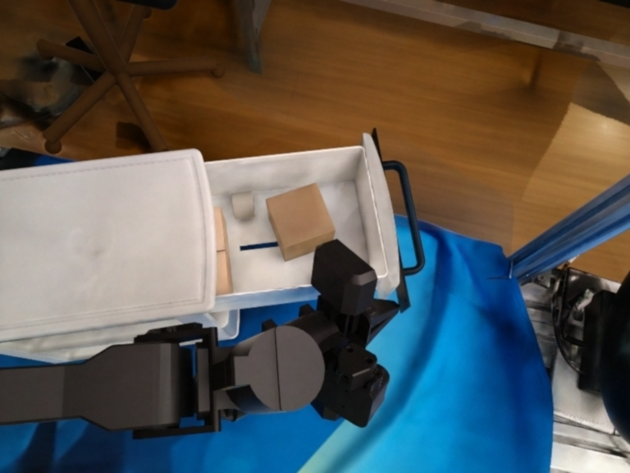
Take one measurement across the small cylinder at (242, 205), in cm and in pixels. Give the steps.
True size ≈ 3.1 cm
Edges: (241, 191), (244, 218)
Size in pixels = √((244 − 241)² + (218 − 191)²) = 27 px
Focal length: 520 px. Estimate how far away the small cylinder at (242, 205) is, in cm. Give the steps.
Depth = focal length × true size / size in pixels = 520 × 3.1 / 27 = 59.7 cm
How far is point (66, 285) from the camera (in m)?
0.484
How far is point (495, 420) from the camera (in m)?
0.649
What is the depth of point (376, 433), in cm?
63.1
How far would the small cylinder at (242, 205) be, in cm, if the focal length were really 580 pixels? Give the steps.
Depth = focal length × true size / size in pixels = 580 × 3.1 / 27 = 66.6 cm
